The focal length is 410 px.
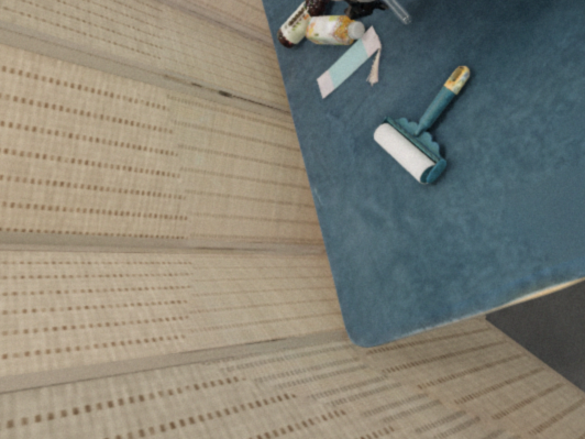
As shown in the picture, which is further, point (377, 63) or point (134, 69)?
point (134, 69)

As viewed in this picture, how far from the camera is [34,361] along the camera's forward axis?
0.74 meters

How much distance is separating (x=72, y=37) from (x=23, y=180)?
1.238ft

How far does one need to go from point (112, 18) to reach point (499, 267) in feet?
4.04

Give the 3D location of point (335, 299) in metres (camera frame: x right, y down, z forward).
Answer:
(0.136, 0.242, 1.262)

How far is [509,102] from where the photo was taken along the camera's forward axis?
0.66 metres

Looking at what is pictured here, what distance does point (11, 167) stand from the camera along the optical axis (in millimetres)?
994

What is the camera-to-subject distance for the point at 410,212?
0.81 m

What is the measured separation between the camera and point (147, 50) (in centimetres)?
119.4

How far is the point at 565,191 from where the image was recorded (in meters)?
0.58

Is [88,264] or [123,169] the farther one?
[123,169]

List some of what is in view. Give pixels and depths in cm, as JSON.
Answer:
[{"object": "dark brown bottle", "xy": [293, 25], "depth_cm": 109.9}, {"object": "juice bottle", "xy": [318, 31], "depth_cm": 100.9}]

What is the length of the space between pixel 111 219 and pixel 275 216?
52.3 cm

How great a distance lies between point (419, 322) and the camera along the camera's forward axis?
77.5 centimetres

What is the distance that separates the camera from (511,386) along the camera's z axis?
105.0 cm

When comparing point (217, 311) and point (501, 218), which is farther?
point (217, 311)

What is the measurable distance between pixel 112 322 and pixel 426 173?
2.283 feet

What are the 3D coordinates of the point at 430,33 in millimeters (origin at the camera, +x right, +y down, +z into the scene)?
(287, -386, 799)
